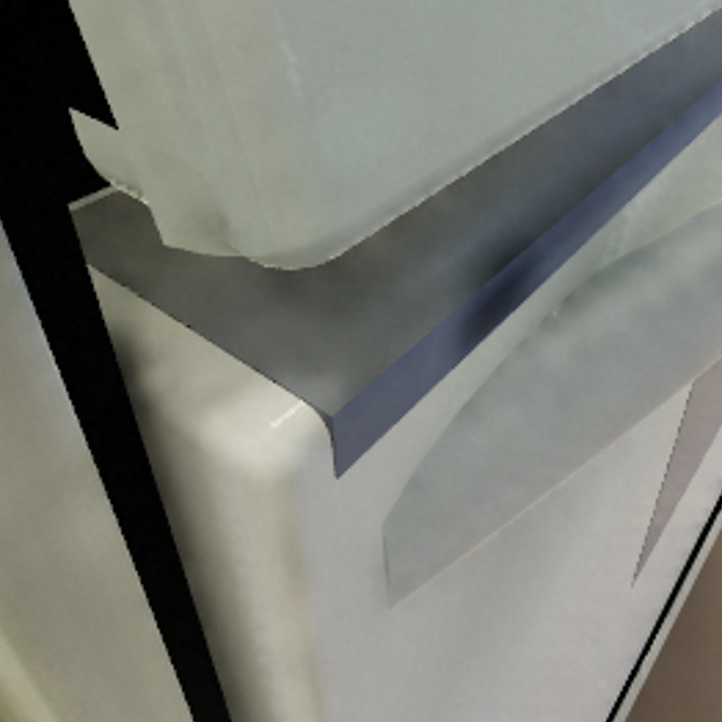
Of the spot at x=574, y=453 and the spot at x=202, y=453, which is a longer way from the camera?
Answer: the spot at x=574, y=453
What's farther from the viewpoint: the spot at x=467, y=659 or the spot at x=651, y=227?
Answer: the spot at x=467, y=659
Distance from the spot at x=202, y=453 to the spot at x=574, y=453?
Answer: roughly 55 millimetres
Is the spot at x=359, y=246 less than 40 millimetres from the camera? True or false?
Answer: false
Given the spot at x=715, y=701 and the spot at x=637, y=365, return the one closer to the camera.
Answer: the spot at x=637, y=365
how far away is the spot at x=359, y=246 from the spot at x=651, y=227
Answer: roughly 61 millimetres
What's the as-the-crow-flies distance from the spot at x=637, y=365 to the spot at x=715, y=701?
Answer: roughly 861 millimetres
